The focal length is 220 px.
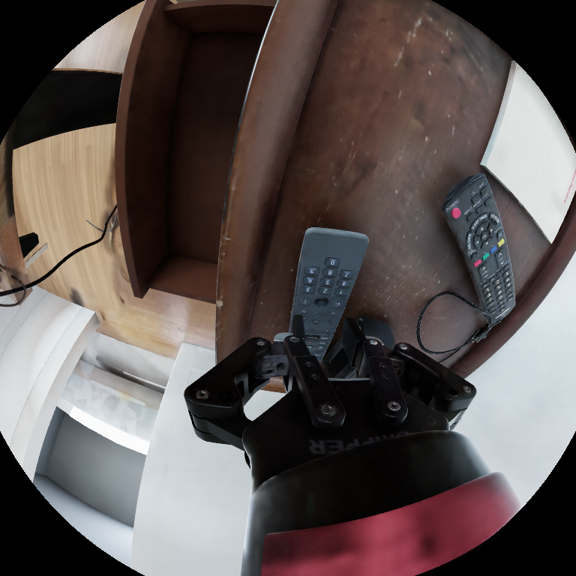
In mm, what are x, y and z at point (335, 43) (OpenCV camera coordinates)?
(30, -155, 75)

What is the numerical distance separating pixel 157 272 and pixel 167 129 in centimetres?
20.0

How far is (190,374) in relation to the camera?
1234mm

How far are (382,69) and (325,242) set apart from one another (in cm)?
13.2

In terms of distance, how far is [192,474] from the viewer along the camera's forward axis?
78.6 cm

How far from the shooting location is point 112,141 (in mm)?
576

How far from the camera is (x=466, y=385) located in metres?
0.077

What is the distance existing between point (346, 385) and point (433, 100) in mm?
191

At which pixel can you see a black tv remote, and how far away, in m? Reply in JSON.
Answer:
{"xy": [483, 244], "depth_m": 0.133}

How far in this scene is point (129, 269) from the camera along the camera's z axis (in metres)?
0.231

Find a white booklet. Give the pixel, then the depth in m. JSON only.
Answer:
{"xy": [509, 171], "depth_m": 0.102}

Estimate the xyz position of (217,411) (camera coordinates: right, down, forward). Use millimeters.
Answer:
(-26, 45, 70)

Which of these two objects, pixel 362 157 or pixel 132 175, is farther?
pixel 132 175

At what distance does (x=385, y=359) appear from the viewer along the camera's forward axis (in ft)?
0.320

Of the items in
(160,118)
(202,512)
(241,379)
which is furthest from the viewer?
(202,512)

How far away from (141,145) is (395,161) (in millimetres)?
240

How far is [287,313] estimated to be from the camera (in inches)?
8.93

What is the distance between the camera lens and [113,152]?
609 mm

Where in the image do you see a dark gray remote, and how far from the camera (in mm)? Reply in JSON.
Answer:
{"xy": [332, 274], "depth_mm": 161}

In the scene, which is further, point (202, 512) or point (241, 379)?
point (202, 512)
